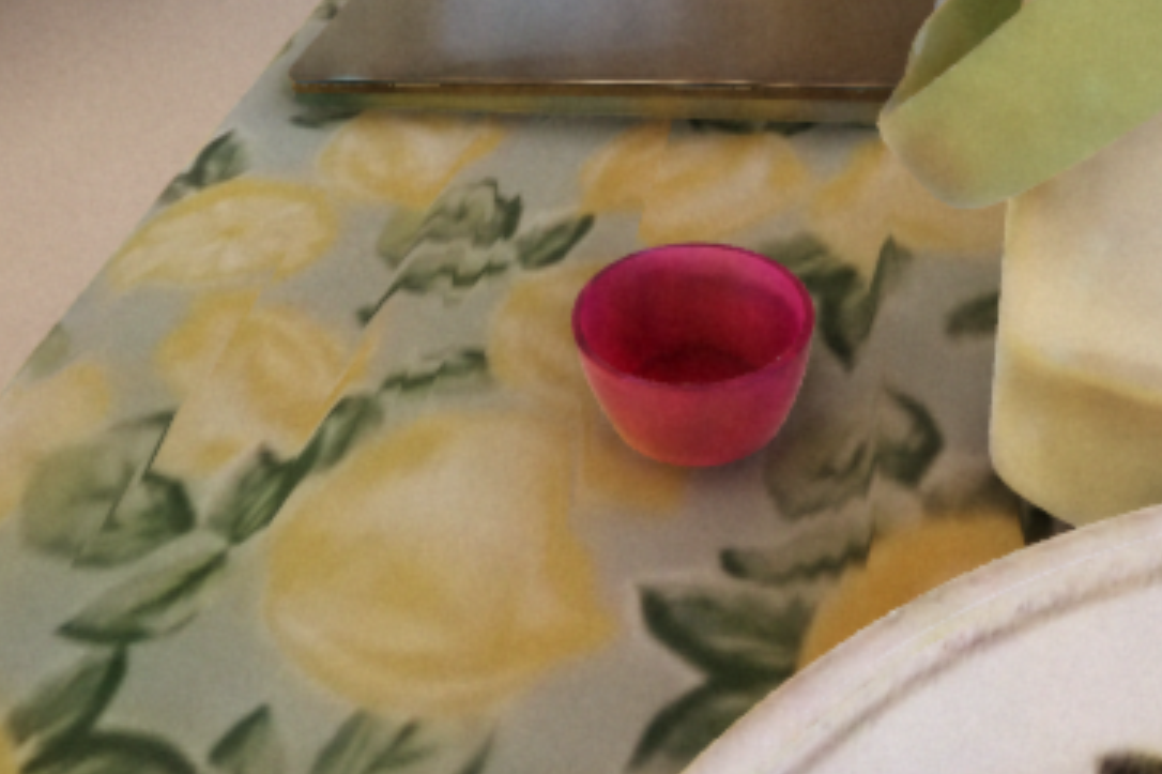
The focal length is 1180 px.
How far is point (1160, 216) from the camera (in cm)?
19.1
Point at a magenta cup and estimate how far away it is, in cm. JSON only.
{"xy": [662, 345], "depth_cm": 32.7}
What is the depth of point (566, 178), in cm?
41.0
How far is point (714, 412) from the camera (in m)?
0.276
